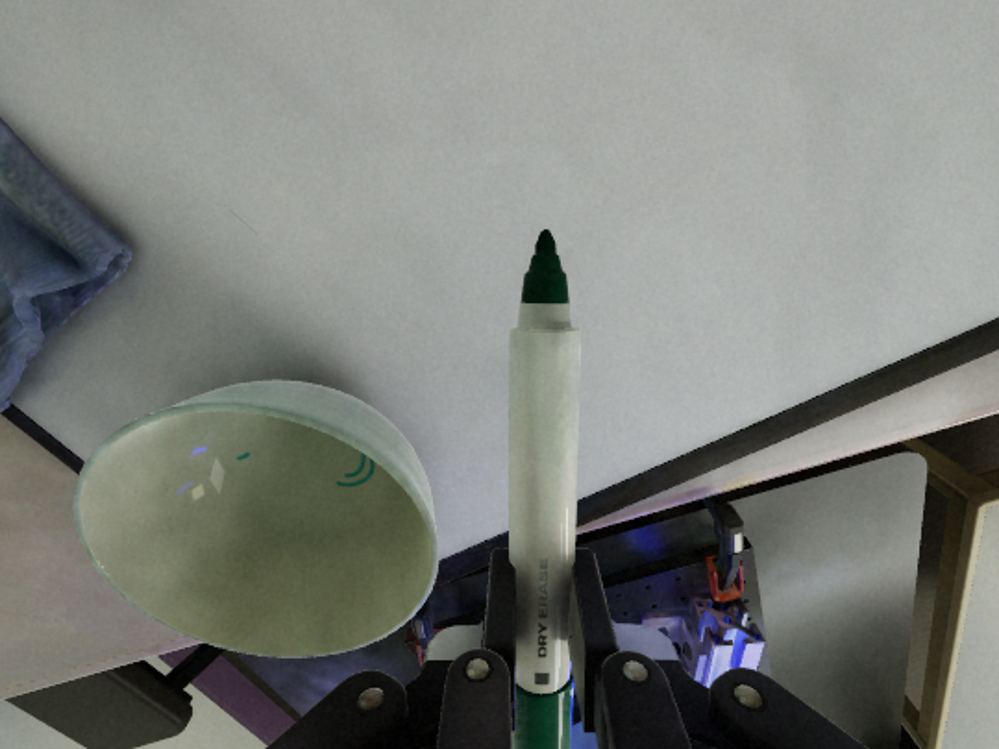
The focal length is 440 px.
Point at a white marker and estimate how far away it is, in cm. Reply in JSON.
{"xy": [552, 378], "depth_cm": 9.9}
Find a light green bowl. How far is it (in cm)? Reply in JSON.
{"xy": [250, 503], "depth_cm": 25.5}
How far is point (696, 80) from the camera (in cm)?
18.4
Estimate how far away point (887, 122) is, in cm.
19.5
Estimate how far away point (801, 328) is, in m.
0.24
